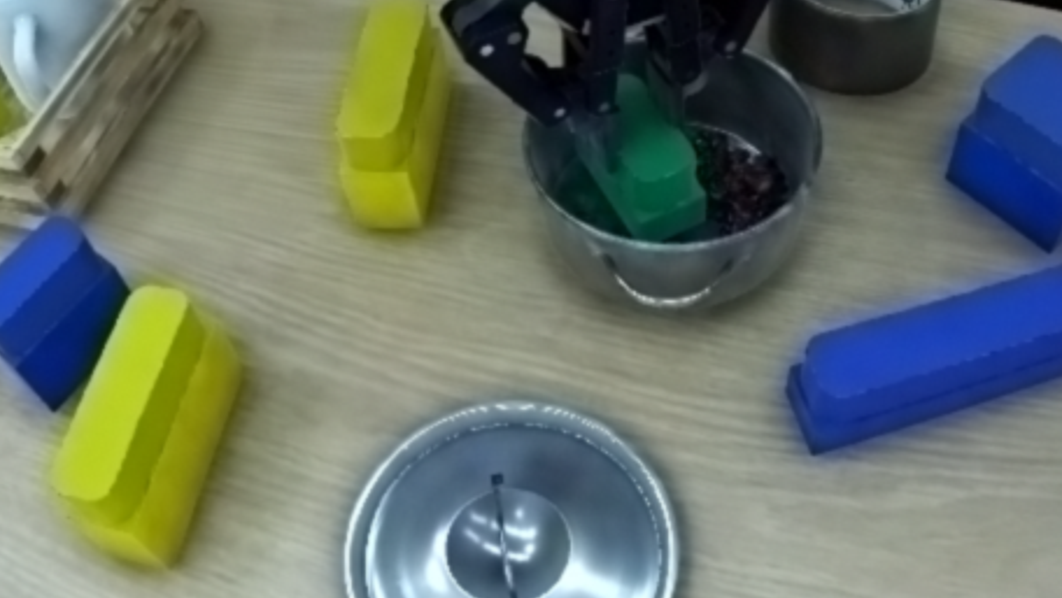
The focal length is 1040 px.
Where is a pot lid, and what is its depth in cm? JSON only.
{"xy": [459, 559], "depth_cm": 35.3}
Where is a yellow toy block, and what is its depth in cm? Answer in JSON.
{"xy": [182, 368], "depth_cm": 36.6}
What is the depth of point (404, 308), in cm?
43.4
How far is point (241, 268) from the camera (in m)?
0.451
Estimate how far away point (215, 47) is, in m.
0.552
